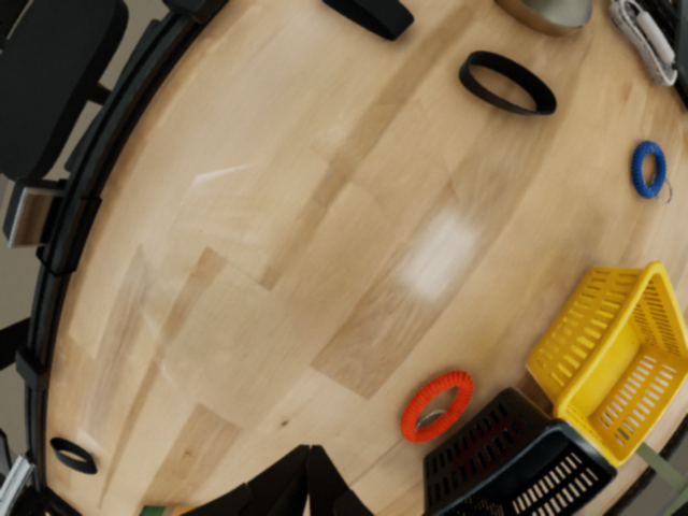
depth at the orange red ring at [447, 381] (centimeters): 17.8
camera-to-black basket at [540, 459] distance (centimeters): 20.3
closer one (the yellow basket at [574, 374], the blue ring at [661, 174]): yellow basket
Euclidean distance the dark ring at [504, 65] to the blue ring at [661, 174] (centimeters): 17.7
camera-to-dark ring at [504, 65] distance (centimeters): 14.6
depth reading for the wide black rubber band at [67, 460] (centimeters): 17.8
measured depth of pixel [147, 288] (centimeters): 17.4
